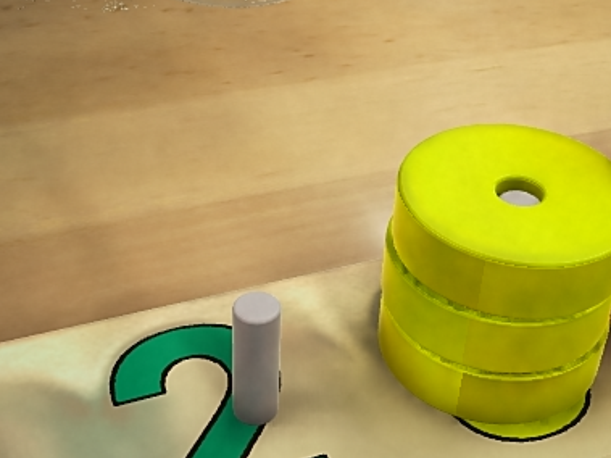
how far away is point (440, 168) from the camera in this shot Point (440, 168) sits about 15.6 centimetres away.
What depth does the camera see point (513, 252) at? I'd estimate 14.1 centimetres.
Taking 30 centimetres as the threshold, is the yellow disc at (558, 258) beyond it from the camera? no
